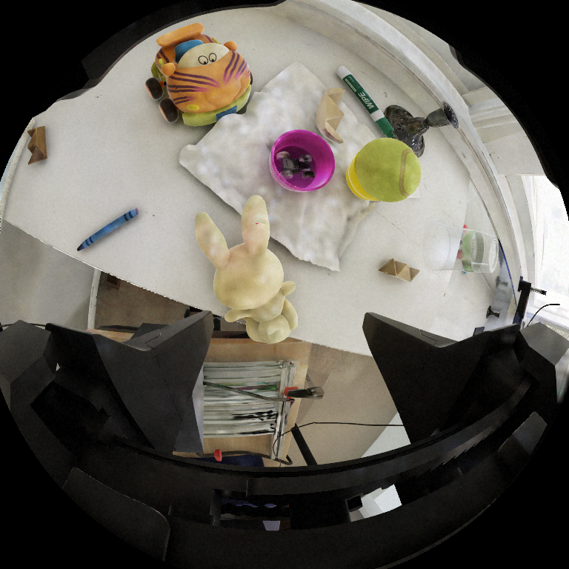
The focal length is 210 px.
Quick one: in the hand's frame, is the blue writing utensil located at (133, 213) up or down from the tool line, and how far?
up 69 mm
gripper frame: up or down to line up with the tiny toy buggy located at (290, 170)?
up
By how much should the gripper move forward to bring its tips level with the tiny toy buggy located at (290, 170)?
about 91 mm
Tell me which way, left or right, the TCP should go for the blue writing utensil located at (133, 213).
left
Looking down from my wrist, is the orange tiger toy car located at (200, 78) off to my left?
yep
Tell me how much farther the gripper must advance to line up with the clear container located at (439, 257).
about 147 mm
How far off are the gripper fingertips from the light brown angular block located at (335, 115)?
about 206 mm
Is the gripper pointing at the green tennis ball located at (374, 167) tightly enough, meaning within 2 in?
nope
